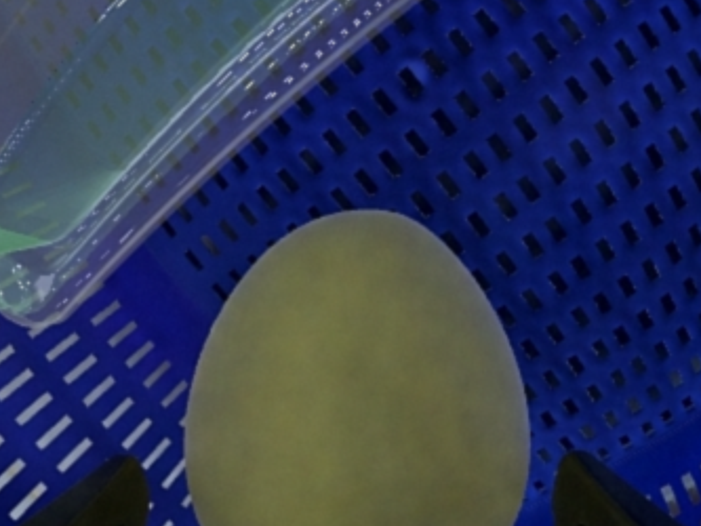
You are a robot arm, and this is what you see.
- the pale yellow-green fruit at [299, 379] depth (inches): 2.7
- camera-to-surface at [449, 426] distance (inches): 2.7
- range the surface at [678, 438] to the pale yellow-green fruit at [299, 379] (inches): 5.2
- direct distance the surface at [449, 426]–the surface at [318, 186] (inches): 2.7
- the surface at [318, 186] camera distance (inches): 4.6
